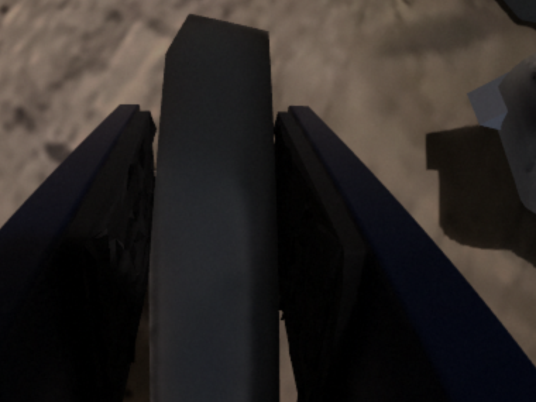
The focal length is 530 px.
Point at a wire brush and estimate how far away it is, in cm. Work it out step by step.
Position in the image: (233, 287)
Edge pixels: (149, 395), (278, 395)
Size in pixels = 278 - 149 = 129 px
Physical size: about 1.9 cm
Depth = focal length * physical size / size in pixels = 530 * 1.9 / 129 = 7.8 cm
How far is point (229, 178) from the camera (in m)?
0.080
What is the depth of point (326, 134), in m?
0.070
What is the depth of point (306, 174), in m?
0.059
